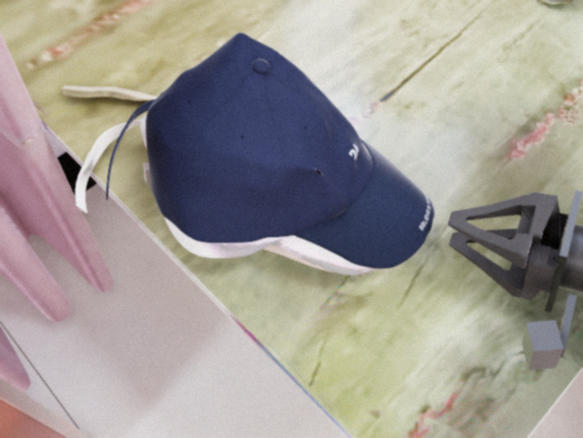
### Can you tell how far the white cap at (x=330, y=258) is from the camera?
55.1 cm.

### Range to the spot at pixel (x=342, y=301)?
58.6 cm.

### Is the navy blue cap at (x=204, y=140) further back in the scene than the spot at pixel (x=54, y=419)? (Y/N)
N.

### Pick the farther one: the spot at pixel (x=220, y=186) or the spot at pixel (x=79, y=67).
The spot at pixel (x=79, y=67).

